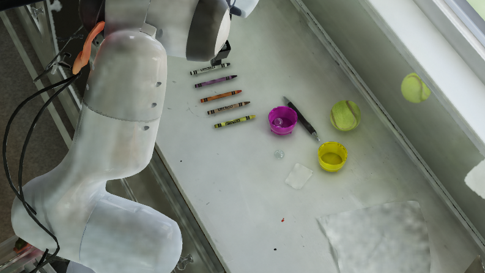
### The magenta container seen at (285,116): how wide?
0.2 ft

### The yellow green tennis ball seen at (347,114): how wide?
0.2 ft

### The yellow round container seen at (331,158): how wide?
0.2 ft

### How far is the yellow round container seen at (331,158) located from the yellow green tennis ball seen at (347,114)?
0.3 ft

